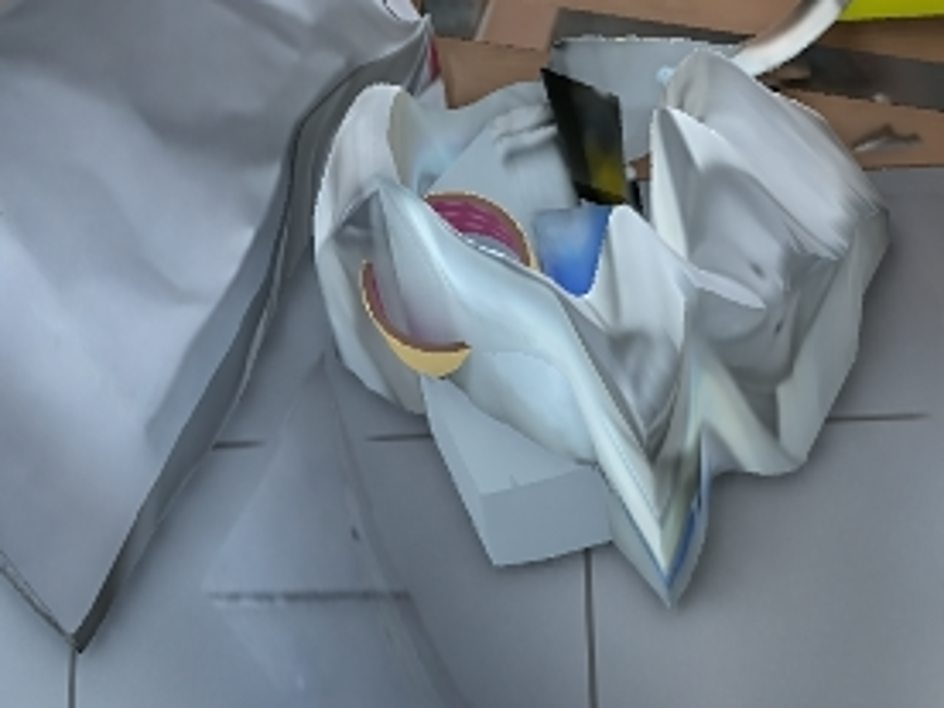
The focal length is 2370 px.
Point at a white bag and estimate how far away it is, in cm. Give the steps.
Pixel: (730, 282)
Edge pixels: (366, 383), (878, 260)
Span in the image = sqrt((878 - 366)^2 + (383 - 260)^2) = 527 px
Actual span: about 27.3 cm
Distance from the camera = focal length * actual span / span in the image = 2370 * 27.3 / 527 = 122.8 cm
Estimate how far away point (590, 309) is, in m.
1.120
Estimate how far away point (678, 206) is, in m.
1.172
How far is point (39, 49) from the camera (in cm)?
134.4
